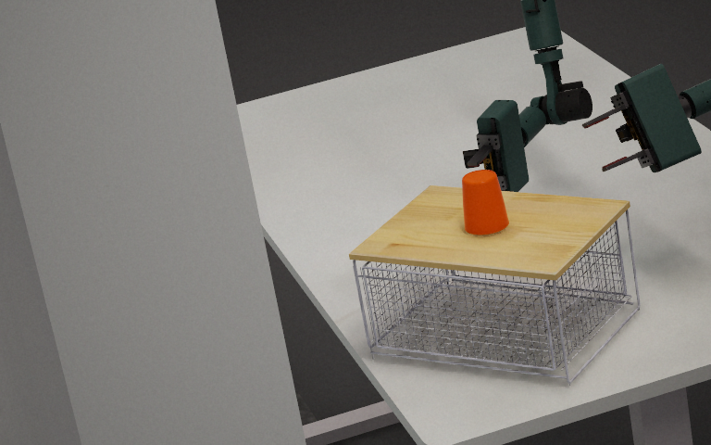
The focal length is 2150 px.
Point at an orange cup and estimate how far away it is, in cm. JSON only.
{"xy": [490, 221], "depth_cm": 331.2}
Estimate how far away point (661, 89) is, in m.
3.373
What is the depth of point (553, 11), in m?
3.733
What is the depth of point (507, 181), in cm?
362.6
